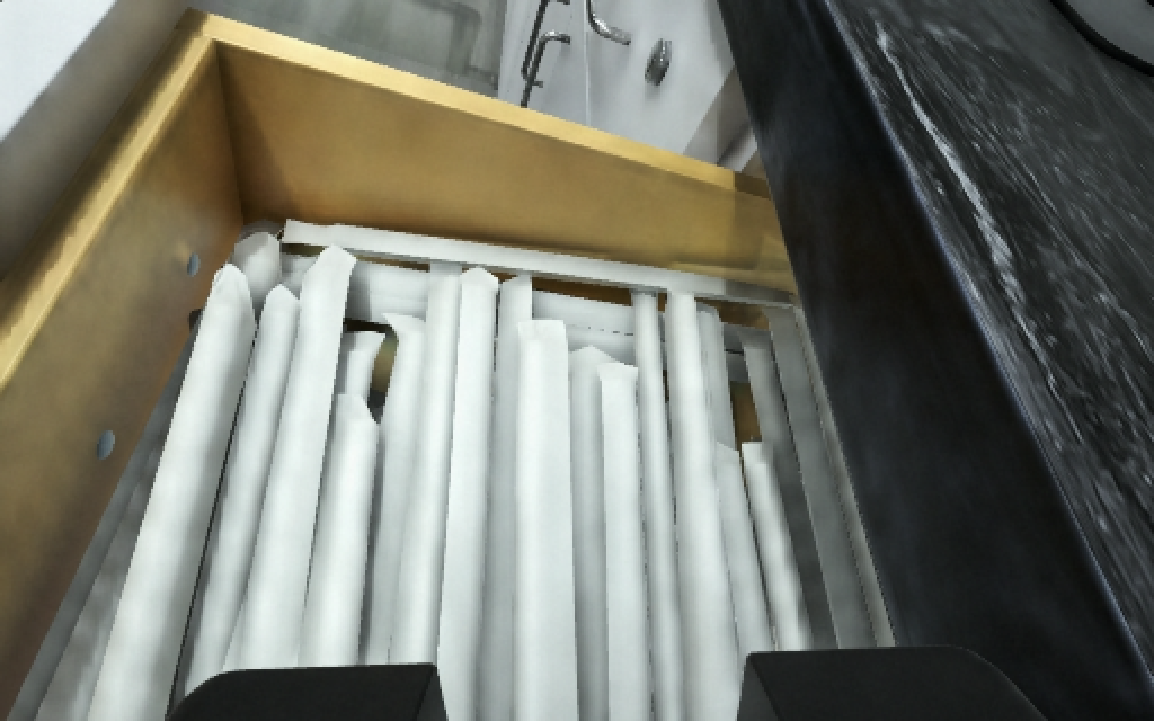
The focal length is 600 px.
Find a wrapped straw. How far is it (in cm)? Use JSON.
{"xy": [535, 661], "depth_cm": 16.0}
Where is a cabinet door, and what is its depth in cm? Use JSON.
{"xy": [569, 70], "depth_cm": 57.9}
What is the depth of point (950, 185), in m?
0.135
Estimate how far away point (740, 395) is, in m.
0.290
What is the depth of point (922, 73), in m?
0.168
